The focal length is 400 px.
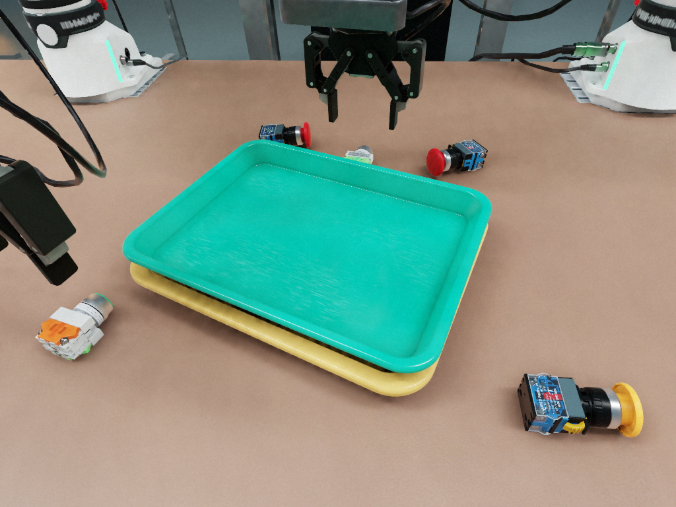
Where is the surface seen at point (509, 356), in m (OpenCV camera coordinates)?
(0.157, 0.094, 0.367)

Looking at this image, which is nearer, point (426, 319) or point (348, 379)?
point (348, 379)

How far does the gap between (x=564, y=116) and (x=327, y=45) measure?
1.485ft

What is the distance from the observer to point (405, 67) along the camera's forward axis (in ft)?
2.871

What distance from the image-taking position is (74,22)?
709mm

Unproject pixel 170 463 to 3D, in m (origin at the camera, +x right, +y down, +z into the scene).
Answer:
(-0.130, 0.163, 0.312)

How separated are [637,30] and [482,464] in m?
0.716

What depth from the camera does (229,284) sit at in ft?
1.304

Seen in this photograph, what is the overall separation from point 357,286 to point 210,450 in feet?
0.617

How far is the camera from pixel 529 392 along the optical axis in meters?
0.312

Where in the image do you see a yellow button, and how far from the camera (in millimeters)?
(550, 409), 301 millimeters

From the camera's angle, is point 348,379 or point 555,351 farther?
point 555,351

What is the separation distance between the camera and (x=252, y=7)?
1.271 m

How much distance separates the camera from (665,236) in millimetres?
471

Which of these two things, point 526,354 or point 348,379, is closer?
point 348,379

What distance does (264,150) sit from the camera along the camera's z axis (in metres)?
0.545

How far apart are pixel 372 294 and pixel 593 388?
7.54 inches

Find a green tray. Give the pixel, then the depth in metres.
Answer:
[402,274], 0.400 metres

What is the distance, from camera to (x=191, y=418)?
337 millimetres
